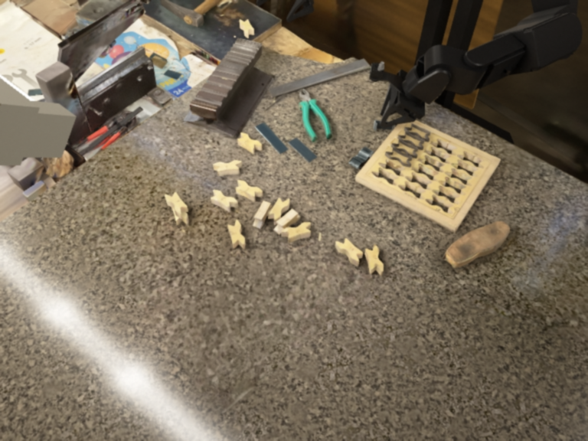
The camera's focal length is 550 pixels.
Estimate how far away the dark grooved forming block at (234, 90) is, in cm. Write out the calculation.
True size ≈ 11.9 cm
Edge pixels: (211, 75), (255, 103)
Size in the image = sqrt((255 - 211)^2 + (103 - 75)^2) = 52 px
Depth = focal length * true size / size in the image = 550 * 11.9 / 52 = 125.9 cm
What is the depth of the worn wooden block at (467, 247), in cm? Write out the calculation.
True size ≈ 13.9 cm
Edge pixels: (443, 259), (509, 228)
Size in the image = sqrt((509 - 443)^2 + (259 - 228)^2) = 73 px
Depth = focal length * true size / size in the image = 550 * 13.9 / 73 = 104.7 cm
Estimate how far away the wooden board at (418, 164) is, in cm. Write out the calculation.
True size ≈ 22.8 cm
Edge pixels: (380, 145), (478, 196)
Size in the image = sqrt((478 - 380)^2 + (196 - 145)^2) = 110 px
Depth = focal length * true size / size in the image = 550 * 22.8 / 110 = 114.0 cm
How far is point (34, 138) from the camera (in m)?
0.403
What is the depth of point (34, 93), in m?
1.328
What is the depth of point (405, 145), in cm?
118.6
